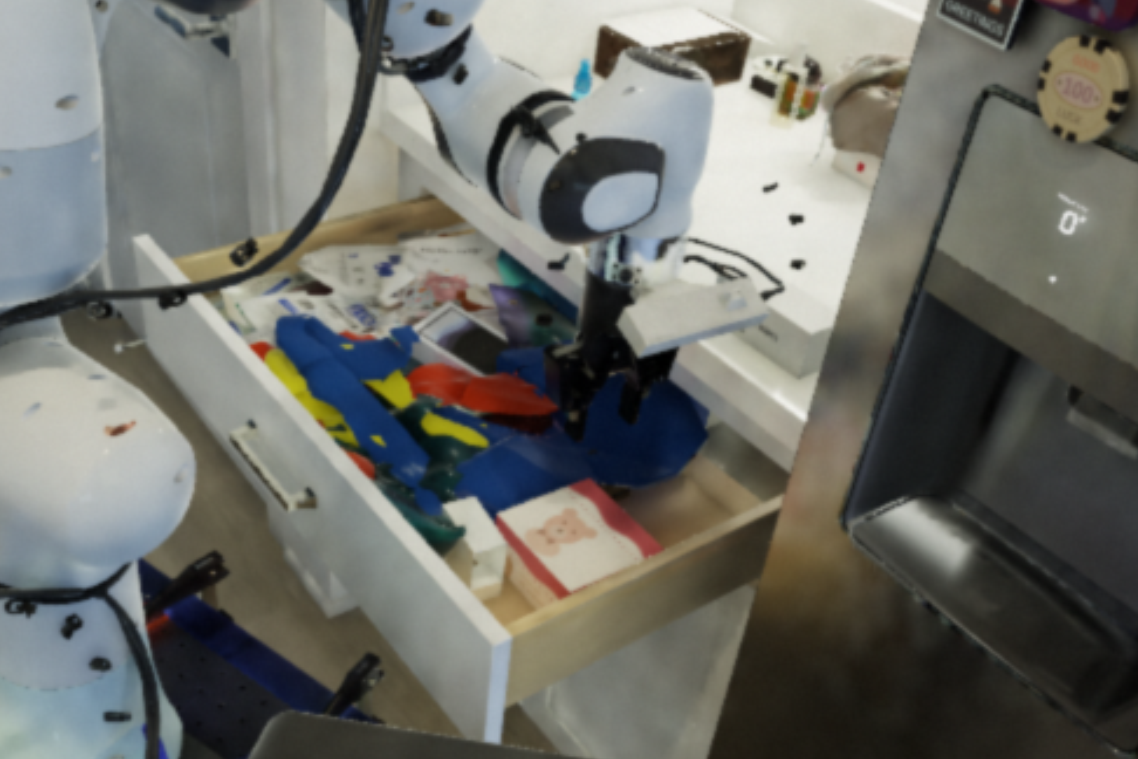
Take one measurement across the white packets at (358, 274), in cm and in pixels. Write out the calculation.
Physical size ≈ 13.5 cm
Endpoints: (312, 274), (416, 274)
Size in the image = 416 - 312 = 104 px
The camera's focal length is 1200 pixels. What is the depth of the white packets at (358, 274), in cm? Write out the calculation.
Depth = focal length × physical size / size in the image = 1200 × 13.5 / 104 = 155.8 cm
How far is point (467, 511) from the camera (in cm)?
119.4
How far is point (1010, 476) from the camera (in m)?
1.029
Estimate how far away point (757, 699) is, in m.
1.194
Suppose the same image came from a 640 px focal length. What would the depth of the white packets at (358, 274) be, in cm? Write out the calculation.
Depth = focal length × physical size / size in the image = 640 × 13.5 / 104 = 83.1 cm
